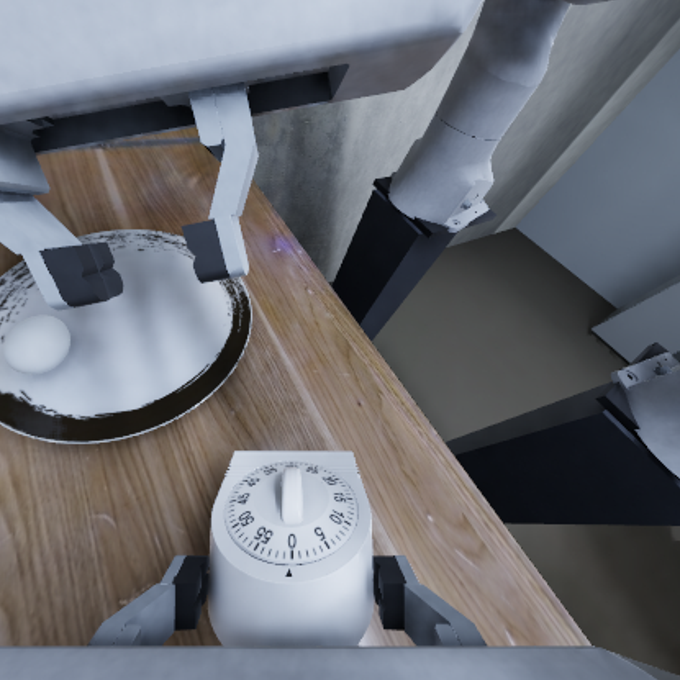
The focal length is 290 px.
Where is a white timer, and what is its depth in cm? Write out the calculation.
Position in the image: (266, 507)
Opposite edges: (209, 548), (371, 548)
Apparent size = 371 - 209 = 162 px
Actual size ≈ 6.9 cm
Distance from the camera = focal length × actual size / apparent size = 290 × 6.9 / 162 = 12.4 cm
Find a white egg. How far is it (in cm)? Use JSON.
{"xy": [46, 336], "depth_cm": 24.6}
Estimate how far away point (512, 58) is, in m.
0.36
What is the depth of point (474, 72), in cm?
38.5
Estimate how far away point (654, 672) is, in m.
0.53
